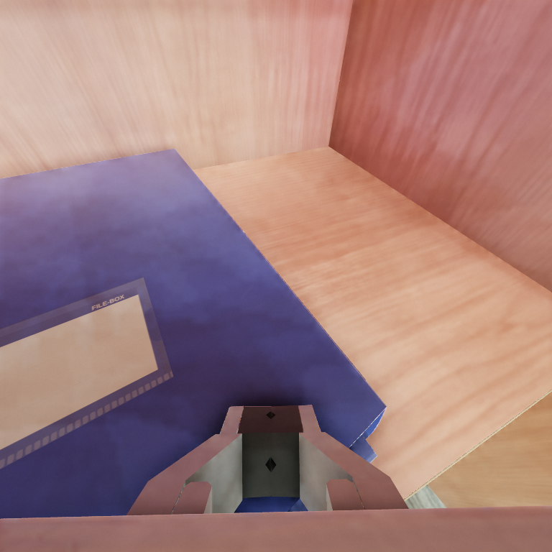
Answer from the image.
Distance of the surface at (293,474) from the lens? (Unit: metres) ~0.064 m
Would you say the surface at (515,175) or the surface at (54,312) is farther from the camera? the surface at (515,175)
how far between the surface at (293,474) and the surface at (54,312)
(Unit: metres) ~0.134 m
